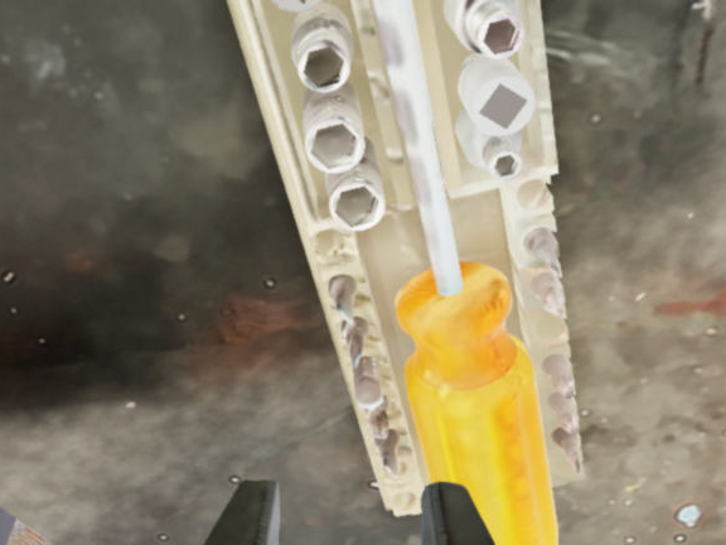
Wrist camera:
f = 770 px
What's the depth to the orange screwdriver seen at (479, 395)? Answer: 16.8cm
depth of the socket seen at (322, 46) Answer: 13.4cm
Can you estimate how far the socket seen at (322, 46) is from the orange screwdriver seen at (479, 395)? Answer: 8.1cm
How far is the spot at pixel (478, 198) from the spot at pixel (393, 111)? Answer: 3.0cm
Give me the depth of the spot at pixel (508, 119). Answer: 14.3cm
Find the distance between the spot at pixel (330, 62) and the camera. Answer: 14.3cm
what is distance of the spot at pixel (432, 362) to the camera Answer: 17.0cm
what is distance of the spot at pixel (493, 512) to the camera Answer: 18.5cm
